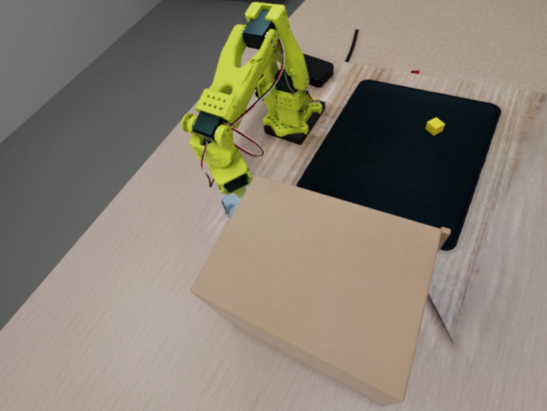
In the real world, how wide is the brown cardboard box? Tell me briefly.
Looks like 7.9 inches.
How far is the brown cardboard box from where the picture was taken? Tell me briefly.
Approximately 11.9 inches.
